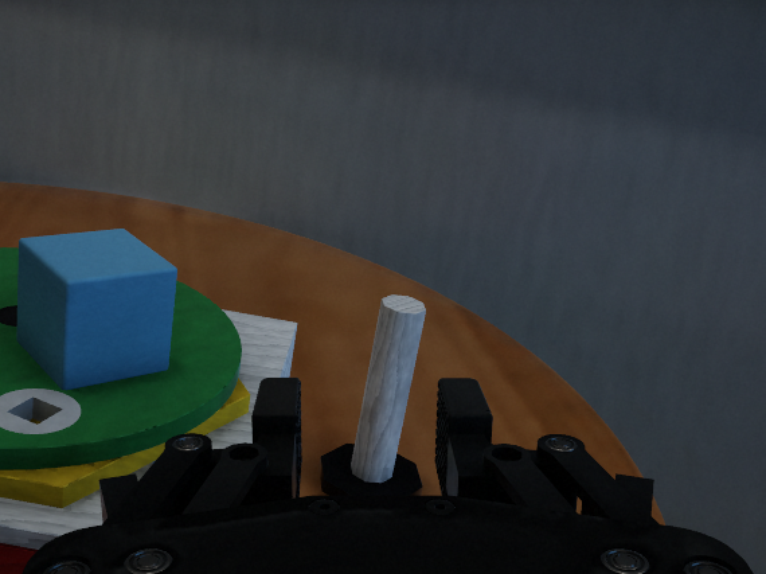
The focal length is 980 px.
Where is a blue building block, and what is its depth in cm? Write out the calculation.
Position in the image: (96, 335)
Edges: (17, 309), (173, 309)
Size in the image = 173 − 17 = 156 px
True size ≈ 4.1 cm
Depth = focal length × true size ÷ size in the image = 980 × 4.1 ÷ 156 = 25.8 cm
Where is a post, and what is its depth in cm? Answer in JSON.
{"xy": [403, 331], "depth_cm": 36.0}
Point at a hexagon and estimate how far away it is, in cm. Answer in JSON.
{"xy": [50, 487], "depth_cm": 21.6}
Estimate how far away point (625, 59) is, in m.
0.62
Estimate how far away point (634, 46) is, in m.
0.62
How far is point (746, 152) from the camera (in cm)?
64.0
